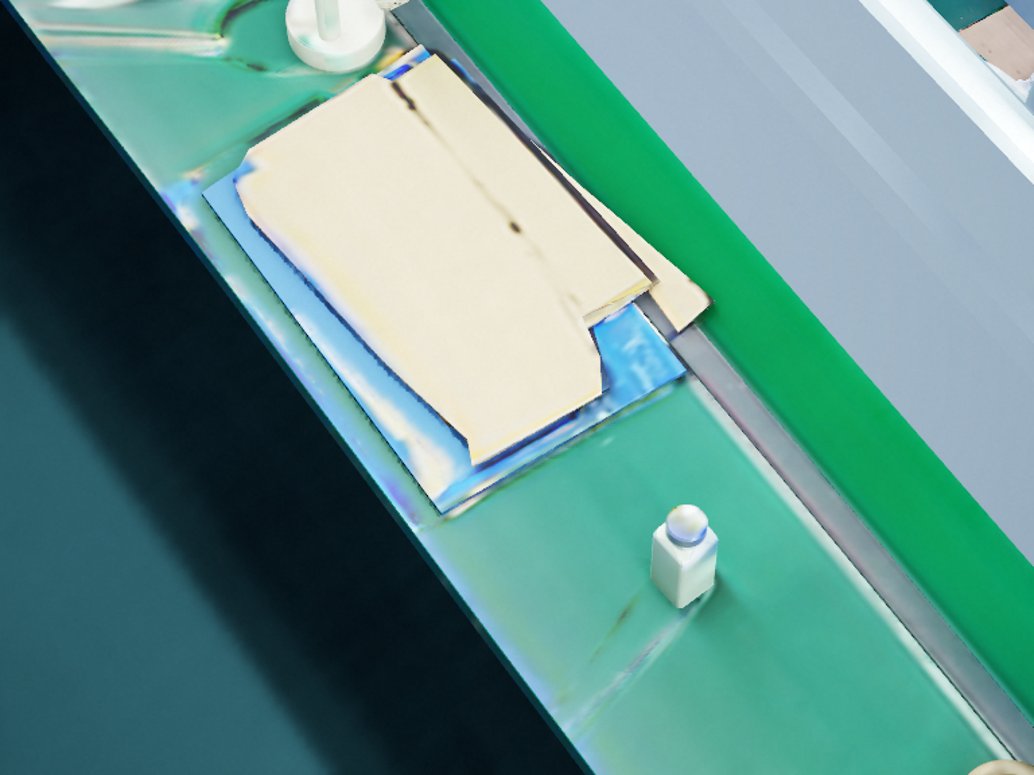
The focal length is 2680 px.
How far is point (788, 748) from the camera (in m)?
2.542
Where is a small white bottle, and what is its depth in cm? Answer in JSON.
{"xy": [673, 572], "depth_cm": 256.1}
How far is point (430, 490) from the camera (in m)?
2.674
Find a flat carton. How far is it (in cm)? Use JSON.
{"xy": [675, 298], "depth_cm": 277.9}
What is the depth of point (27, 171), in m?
3.884
